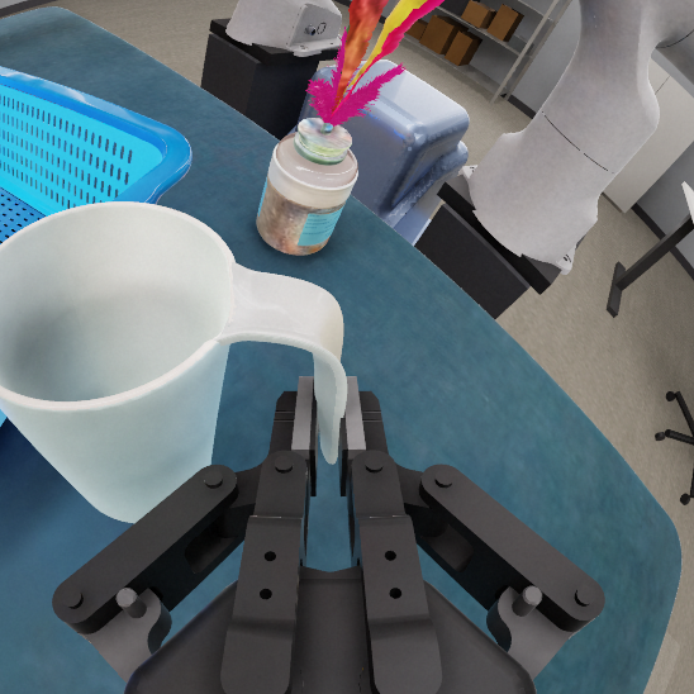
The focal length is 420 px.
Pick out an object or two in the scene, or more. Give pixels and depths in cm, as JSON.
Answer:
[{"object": "blue basket", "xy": [146, 181], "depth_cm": 19.6}, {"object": "clear jar", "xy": [276, 217], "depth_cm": 31.1}, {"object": "white cup", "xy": [131, 294], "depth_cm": 14.1}]

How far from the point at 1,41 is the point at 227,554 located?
32.78 inches

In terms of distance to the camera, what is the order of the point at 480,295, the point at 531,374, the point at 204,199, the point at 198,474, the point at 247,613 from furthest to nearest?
the point at 480,295 → the point at 531,374 → the point at 204,199 → the point at 198,474 → the point at 247,613

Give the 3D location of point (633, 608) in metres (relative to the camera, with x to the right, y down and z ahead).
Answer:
(0.286, 0.254, 0.288)

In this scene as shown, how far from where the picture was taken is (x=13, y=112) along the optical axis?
22.4 cm

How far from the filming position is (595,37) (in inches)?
10.22

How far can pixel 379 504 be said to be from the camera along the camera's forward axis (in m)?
0.097

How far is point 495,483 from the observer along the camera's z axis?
30.5cm

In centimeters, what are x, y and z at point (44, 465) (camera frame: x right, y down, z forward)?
(-18.3, 7.3, 20.1)

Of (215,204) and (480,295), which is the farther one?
(480,295)

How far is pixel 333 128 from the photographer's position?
0.922 ft

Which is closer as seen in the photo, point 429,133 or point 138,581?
point 138,581

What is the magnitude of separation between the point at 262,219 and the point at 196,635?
1.009 feet

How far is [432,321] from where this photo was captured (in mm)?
364

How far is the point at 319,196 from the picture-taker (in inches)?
11.31

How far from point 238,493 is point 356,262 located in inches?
11.38

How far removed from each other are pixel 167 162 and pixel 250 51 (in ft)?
1.563

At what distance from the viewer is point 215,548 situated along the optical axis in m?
0.103
